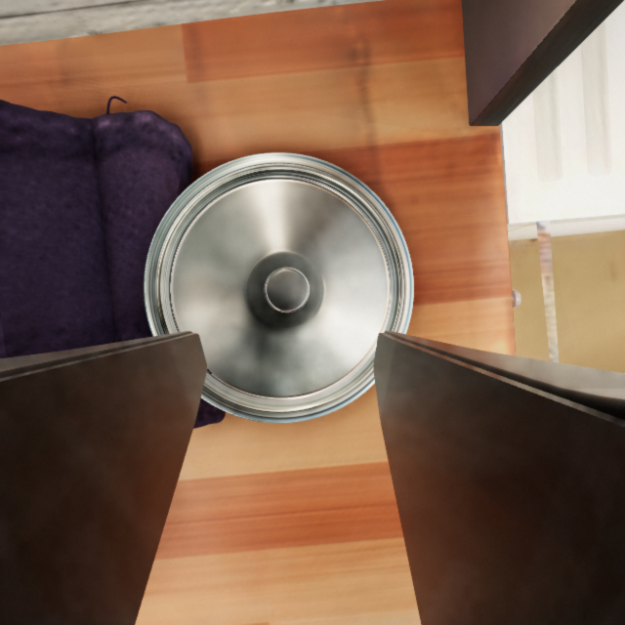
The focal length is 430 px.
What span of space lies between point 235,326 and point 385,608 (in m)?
0.12

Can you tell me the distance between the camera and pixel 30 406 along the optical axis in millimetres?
38

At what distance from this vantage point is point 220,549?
16.5cm

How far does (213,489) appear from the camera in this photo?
0.16 metres

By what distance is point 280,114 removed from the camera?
155 mm

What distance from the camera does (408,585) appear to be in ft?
0.54

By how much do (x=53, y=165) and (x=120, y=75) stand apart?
0.05 m

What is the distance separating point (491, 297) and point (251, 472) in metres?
0.11

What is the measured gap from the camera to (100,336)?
0.470 feet

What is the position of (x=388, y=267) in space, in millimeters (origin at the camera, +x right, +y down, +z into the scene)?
(28, -17, 157)

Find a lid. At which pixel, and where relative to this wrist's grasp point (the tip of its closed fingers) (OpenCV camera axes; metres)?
[302, 265], offset (0.001, -0.024, 0.056)

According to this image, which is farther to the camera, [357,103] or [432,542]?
[357,103]

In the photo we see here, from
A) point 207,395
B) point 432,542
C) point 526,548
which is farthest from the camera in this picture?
point 207,395

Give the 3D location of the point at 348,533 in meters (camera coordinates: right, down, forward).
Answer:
(0.014, 0.085, 0.164)

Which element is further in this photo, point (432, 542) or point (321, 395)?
point (321, 395)

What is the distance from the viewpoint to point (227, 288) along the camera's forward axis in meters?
0.15

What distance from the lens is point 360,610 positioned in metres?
0.17

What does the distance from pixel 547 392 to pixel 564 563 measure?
0.01 meters
